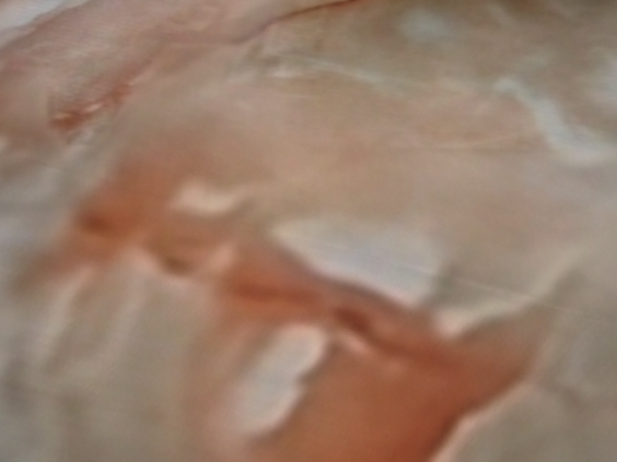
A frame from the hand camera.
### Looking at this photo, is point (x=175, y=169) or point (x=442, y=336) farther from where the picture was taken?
point (x=175, y=169)

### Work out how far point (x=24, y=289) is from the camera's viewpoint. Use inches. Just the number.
8

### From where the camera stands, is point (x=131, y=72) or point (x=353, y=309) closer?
point (x=353, y=309)

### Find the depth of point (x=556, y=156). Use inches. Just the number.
8

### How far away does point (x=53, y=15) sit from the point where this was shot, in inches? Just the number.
10

